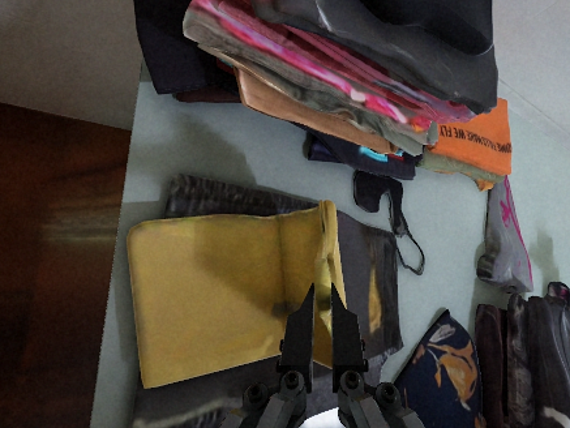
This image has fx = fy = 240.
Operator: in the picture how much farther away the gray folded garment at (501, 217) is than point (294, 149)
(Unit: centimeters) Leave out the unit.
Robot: 16.1
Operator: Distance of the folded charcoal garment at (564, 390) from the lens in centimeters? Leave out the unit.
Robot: 29.5
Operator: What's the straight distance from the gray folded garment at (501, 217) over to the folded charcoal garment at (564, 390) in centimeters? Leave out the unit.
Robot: 33.4
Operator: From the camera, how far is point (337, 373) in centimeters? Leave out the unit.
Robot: 9.6
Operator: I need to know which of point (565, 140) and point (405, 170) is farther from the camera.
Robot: point (565, 140)
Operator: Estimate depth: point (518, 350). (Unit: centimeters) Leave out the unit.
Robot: 34.9
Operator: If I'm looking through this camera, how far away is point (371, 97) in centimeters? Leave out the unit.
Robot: 24.8
